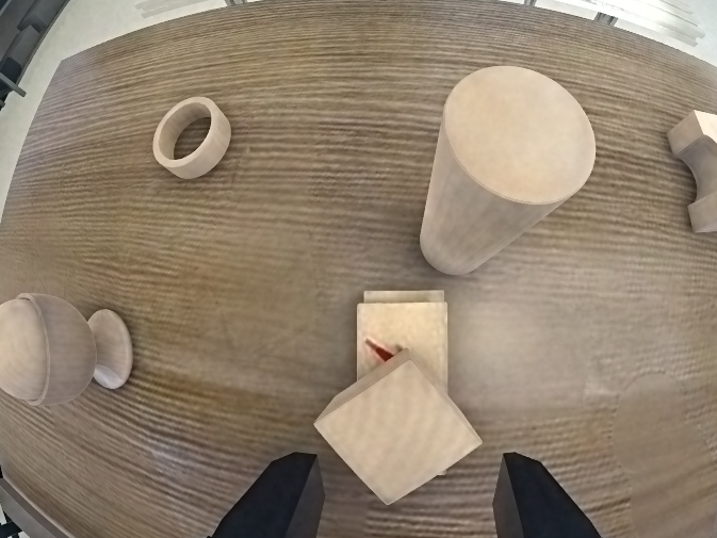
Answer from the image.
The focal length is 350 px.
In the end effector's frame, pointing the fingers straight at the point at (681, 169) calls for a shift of 6.3 inches to the right and 4.0 inches up.
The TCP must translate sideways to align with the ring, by 3.8 inches to the left.
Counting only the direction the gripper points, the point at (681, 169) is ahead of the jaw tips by 3.4 inches.
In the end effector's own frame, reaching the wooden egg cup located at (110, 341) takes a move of 5.9 inches to the left, 0.6 inches up and 1.7 inches forward.
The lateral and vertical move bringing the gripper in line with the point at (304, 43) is 2.3 inches to the left and 6.7 inches up.
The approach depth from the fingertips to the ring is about 2.8 inches.
